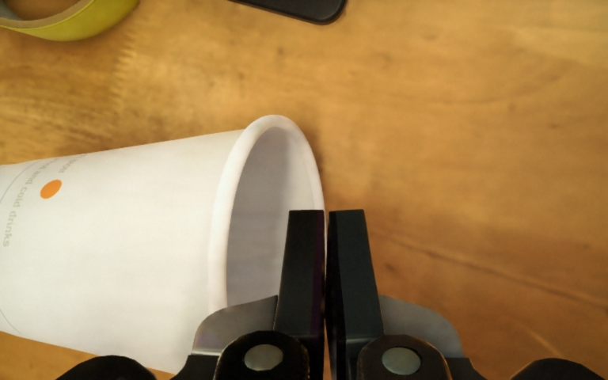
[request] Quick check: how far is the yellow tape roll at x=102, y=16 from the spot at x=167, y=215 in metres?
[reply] 0.108 m.
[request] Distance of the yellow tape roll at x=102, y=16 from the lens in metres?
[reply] 0.242 m.
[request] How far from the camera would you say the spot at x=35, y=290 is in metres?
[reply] 0.190 m.
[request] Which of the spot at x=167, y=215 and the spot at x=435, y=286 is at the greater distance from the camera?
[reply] The spot at x=435, y=286.
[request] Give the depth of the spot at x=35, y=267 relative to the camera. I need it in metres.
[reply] 0.188 m.
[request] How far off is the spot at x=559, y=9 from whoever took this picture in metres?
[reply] 0.219 m.
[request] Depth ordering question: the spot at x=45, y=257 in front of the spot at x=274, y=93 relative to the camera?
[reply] Yep.
